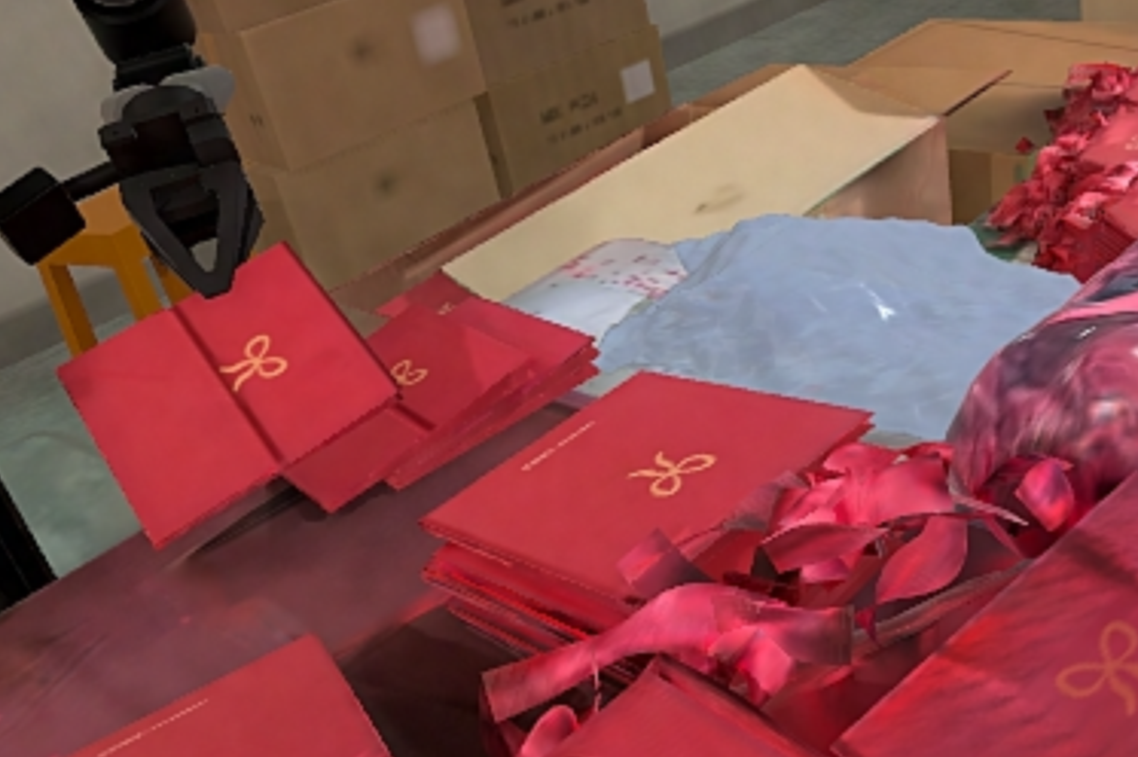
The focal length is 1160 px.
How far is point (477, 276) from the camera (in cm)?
100.8
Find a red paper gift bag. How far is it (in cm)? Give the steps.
Pixel: (236, 422)
Opposite edges: (103, 460), (350, 322)
Span in pixels = √((350 − 103)² + (460 − 322)²) = 283 px
Real span ≈ 14.1 cm
Distance from the camera = focal length × real span / span in pixels = 1160 × 14.1 / 283 = 57.8 cm
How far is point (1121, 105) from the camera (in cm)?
130.2
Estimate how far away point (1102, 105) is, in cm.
137.6
